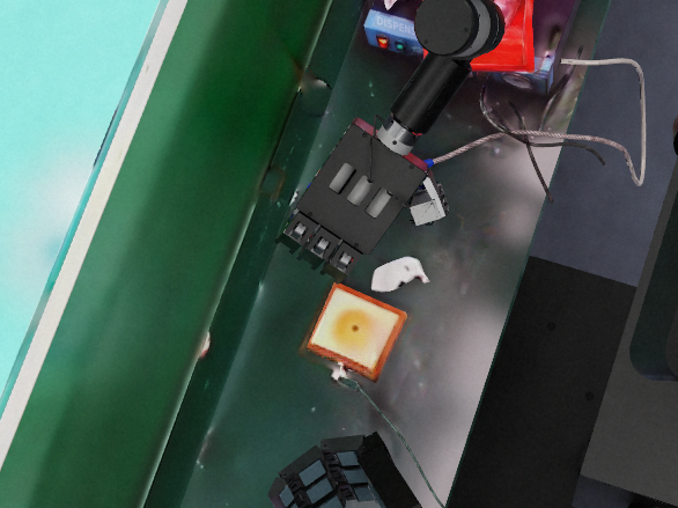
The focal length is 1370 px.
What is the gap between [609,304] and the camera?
7.005 feet

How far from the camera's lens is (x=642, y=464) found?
108.5cm

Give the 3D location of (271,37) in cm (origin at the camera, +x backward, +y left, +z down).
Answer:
(-192.8, 9.4, -30.2)

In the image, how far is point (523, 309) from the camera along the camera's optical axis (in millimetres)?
2152

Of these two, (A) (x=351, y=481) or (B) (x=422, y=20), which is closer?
(B) (x=422, y=20)

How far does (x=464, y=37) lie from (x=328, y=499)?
1.969 ft

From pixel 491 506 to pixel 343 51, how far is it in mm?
722

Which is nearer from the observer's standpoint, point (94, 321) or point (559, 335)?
point (94, 321)

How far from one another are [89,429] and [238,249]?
30.8 cm

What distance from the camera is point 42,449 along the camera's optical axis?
1812mm

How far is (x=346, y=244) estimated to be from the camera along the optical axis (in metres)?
1.563

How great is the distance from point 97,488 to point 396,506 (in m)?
0.466

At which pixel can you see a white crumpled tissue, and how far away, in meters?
(404, 272), 1.790 meters

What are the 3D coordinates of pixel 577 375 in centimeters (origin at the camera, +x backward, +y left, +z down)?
(-211.2, -37.0, 18.8)

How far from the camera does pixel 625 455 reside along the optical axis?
1.089 meters

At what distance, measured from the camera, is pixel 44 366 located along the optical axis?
184.3 cm

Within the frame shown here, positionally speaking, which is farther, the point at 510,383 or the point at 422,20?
the point at 510,383

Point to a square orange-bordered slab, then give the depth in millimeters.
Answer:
[352, 344], 1767 millimeters

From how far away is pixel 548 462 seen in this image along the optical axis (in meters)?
2.083
